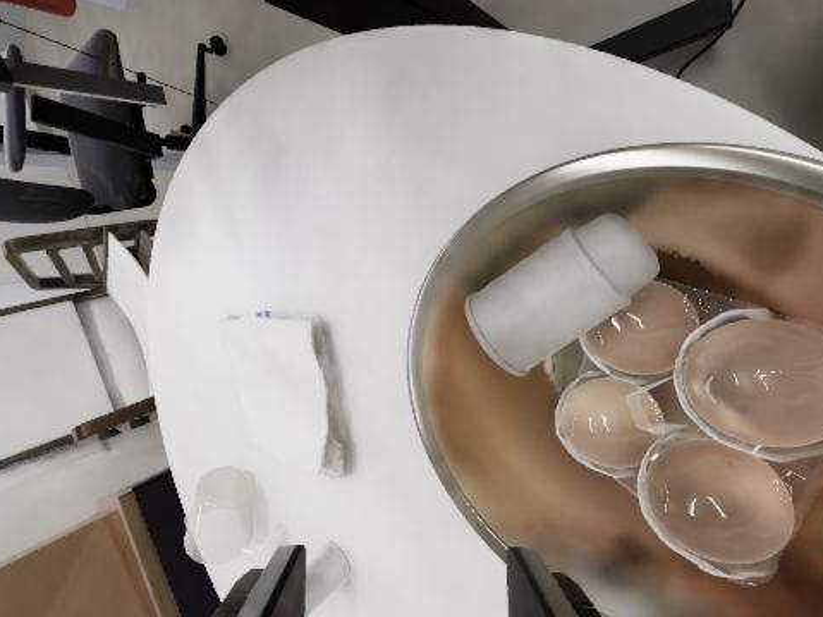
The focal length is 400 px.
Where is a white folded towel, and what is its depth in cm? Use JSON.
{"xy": [289, 360], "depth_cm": 35.9}
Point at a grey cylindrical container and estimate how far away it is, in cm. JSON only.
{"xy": [612, 256], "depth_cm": 14.4}
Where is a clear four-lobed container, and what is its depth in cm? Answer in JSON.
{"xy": [762, 390], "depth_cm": 11.7}
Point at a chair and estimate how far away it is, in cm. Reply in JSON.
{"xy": [43, 341], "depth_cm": 126.6}
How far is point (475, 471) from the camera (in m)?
0.21
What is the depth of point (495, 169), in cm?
22.9
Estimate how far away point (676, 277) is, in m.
0.18
